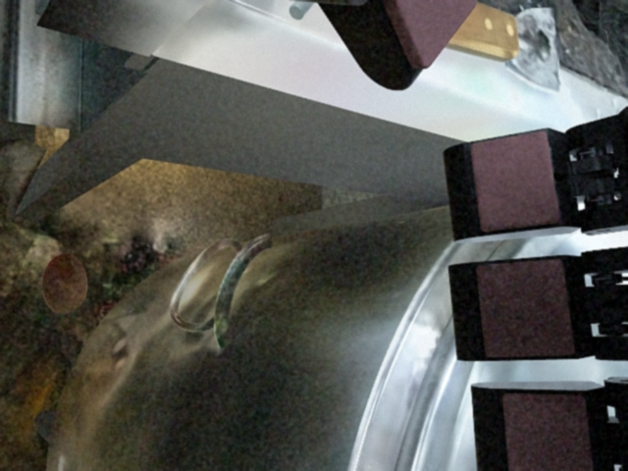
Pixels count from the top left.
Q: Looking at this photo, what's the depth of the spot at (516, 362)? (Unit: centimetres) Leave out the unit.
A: 27
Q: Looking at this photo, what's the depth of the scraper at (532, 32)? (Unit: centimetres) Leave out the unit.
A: 35
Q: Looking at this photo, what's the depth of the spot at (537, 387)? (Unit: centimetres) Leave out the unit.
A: 13
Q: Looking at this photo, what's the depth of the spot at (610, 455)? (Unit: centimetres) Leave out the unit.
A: 12
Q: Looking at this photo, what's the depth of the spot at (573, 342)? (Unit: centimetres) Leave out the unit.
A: 12
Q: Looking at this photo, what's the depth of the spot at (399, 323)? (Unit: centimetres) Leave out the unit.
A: 27
